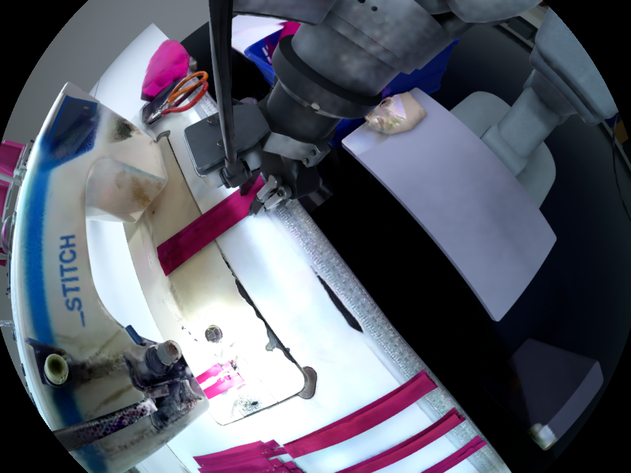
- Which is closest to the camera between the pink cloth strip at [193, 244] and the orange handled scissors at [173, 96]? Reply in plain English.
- Pretty sure it's the pink cloth strip.
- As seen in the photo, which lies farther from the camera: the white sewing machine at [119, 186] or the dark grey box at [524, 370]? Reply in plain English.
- the dark grey box
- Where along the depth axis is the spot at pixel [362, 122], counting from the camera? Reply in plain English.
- 656 millimetres.
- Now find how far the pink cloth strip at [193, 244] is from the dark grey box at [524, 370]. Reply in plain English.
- Around 1259 millimetres.
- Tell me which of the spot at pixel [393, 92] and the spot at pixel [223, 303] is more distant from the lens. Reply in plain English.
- The farther one is the spot at pixel [393, 92].
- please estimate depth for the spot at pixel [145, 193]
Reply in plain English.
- Roughly 294 millimetres from the viewpoint.
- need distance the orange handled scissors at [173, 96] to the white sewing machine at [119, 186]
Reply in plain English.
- They're about 255 millimetres apart.
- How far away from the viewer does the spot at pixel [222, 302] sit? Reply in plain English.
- Looks like 261 millimetres.
